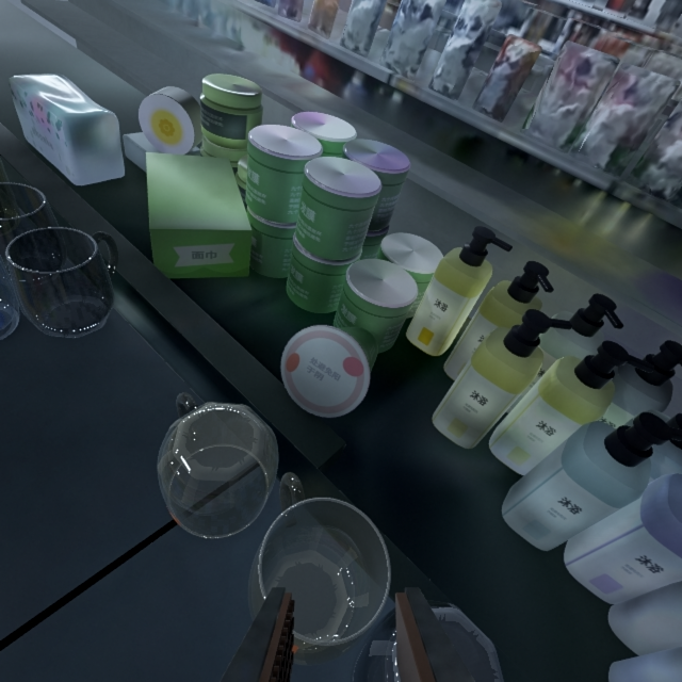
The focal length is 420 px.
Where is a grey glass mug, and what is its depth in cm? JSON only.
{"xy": [55, 279], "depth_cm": 38.4}
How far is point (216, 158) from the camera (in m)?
0.690
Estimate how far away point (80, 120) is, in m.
0.628
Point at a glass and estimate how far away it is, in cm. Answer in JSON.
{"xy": [315, 546], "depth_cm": 34.6}
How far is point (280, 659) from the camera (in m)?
0.098
